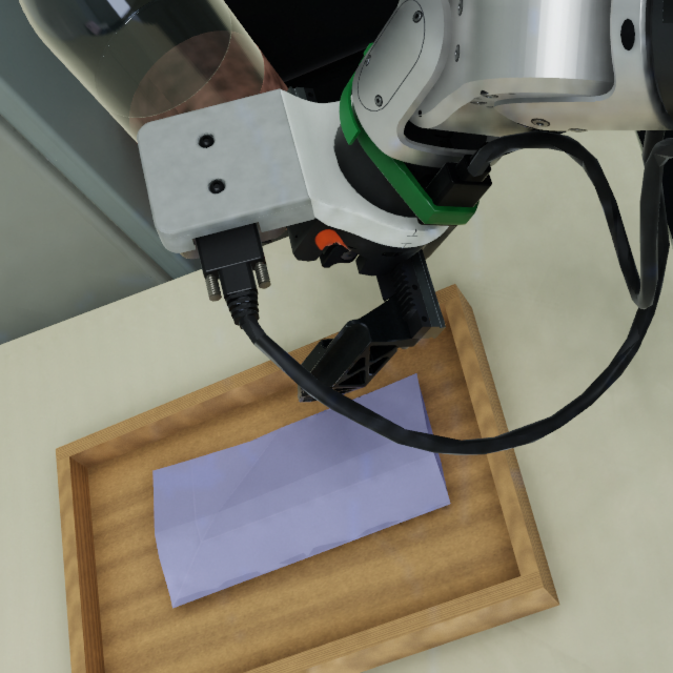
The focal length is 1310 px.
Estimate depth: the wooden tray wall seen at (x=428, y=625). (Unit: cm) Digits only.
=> 55.9
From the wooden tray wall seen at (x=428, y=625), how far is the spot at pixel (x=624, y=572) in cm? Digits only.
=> 8.7
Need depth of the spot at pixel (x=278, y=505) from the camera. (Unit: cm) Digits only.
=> 62.5
